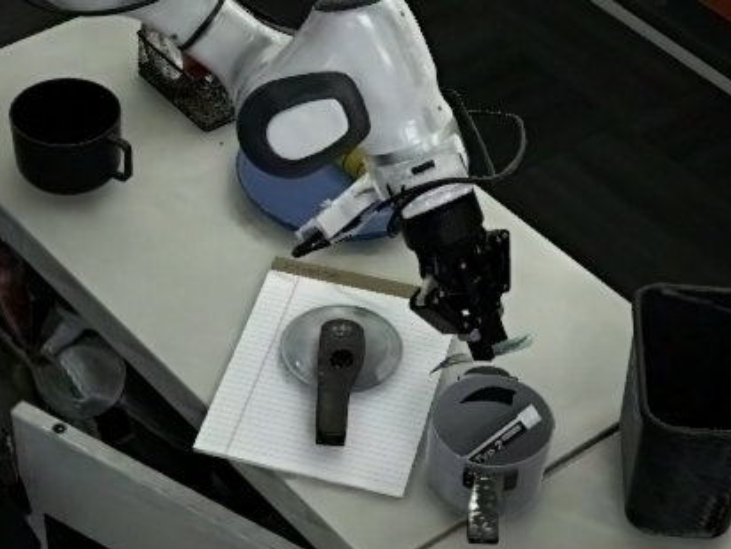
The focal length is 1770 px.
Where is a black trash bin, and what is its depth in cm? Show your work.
Pixel: (723, 382)
Opposite edges: (691, 537), (711, 286)
Size in pixels = sqrt((711 - 691)**2 + (537 - 286)**2) = 252 px
True size ~ 24.3 cm
Depth = focal length * true size / size in pixels = 1770 * 24.3 / 252 = 170.7 cm
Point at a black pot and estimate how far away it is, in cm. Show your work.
Pixel: (62, 121)
Opposite edges: (14, 150), (120, 123)
Size in pixels = sqrt((120 - 14)**2 + (150 - 123)**2) = 109 px
True size ~ 12.5 cm
Depth = focal length * true size / size in pixels = 1770 * 12.5 / 109 = 203.0 cm
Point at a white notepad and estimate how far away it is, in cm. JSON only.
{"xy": [267, 398], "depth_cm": 180.9}
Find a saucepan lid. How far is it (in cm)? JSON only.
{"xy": [373, 345], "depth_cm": 184.4}
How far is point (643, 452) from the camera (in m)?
1.63
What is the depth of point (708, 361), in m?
1.77
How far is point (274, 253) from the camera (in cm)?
197.1
